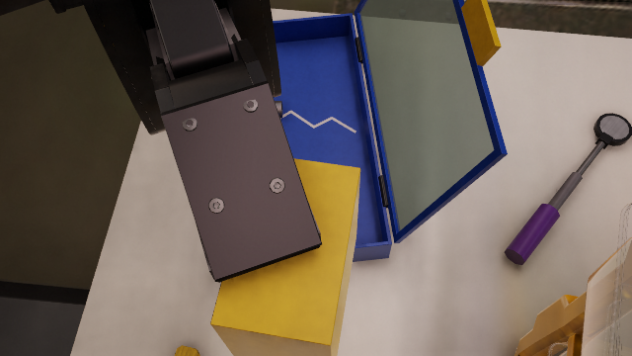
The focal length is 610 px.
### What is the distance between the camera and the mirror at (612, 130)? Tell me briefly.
Maybe 21.9 inches.

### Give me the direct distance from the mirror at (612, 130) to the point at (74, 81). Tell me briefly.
I get 46.1 inches.

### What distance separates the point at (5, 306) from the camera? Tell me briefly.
About 35.9 inches from the camera.

